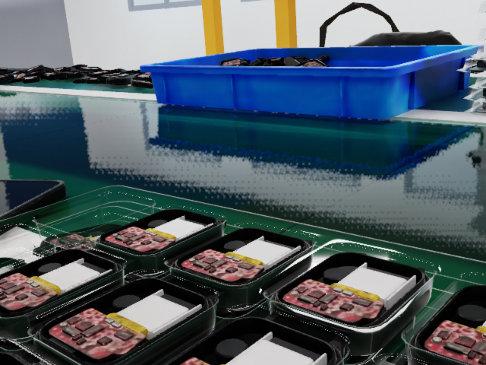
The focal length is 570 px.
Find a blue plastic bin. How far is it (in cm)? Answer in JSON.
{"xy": [394, 74], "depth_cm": 54.1}
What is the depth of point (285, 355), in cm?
14.4
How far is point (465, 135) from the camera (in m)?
0.493
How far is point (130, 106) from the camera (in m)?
0.797
